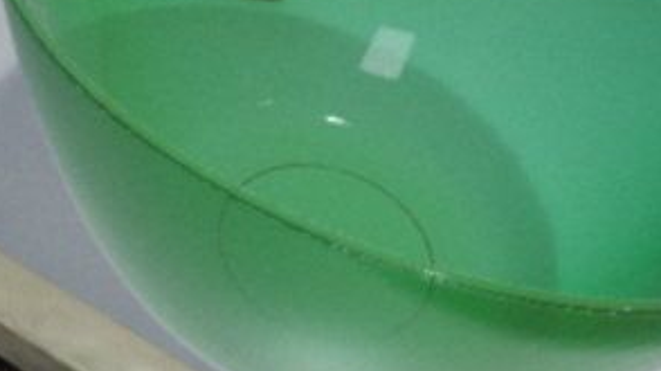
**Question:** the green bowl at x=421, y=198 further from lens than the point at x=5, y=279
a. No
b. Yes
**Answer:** b

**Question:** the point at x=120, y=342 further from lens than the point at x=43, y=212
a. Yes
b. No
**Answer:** b

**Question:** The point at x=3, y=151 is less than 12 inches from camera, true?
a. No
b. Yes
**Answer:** b

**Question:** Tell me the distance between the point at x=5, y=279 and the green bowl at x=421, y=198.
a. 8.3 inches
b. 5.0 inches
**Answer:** b

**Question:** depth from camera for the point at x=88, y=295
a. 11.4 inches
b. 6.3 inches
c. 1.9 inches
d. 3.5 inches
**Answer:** b

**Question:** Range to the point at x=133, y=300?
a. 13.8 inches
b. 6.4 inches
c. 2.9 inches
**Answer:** b

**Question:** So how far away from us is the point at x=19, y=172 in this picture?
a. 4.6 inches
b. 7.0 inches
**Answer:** b

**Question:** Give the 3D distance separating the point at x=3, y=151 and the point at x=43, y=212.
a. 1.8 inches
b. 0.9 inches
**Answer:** b

